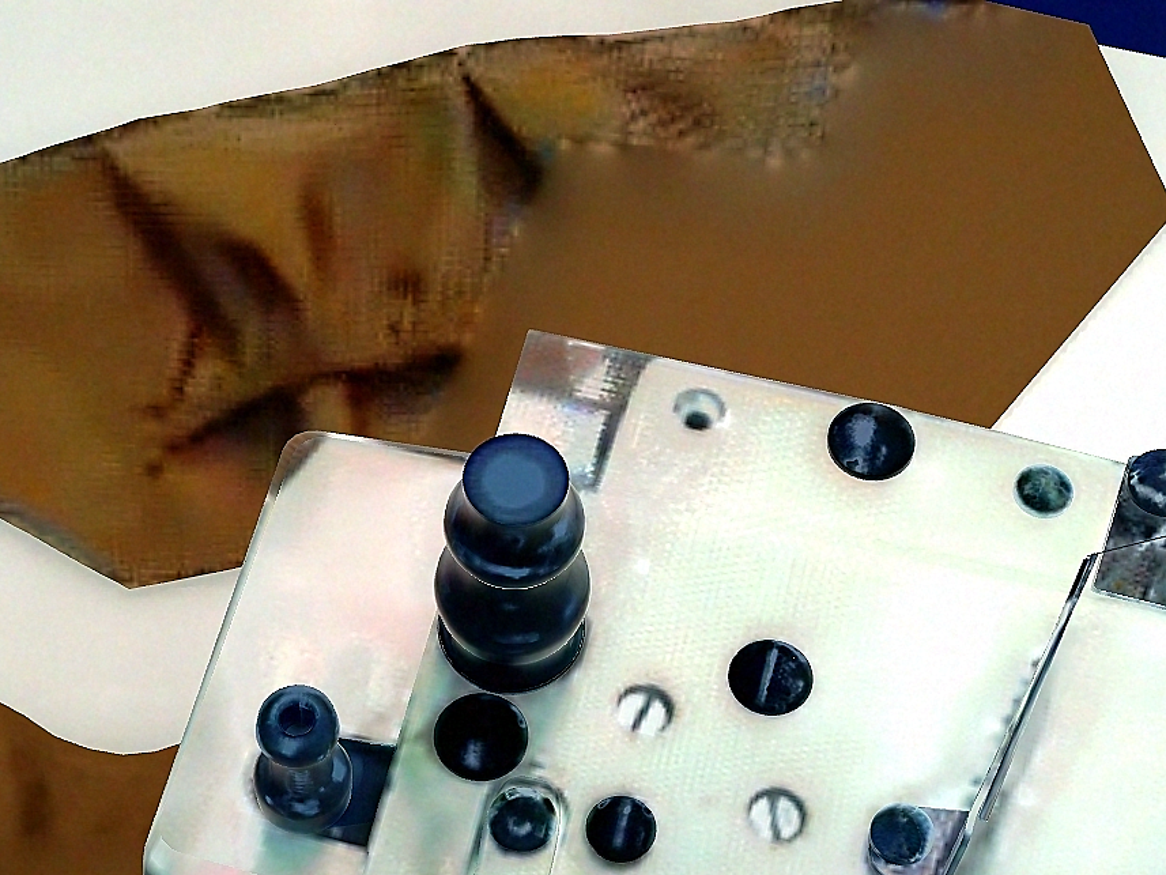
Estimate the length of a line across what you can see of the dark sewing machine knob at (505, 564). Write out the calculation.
True size ≈ 1.9 cm
Opposite edges: (438, 564), (587, 564)
Size in the image = 587 - 438 = 149 px
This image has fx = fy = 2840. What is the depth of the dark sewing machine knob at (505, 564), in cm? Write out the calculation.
Depth = focal length * true size / size in the image = 2840 * 1.9 / 149 = 36.2 cm
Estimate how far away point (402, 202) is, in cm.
65.5
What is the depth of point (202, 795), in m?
0.365
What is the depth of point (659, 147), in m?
0.669
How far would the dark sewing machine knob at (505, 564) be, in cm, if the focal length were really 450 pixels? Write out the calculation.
Depth = focal length * true size / size in the image = 450 * 1.9 / 149 = 5.7 cm
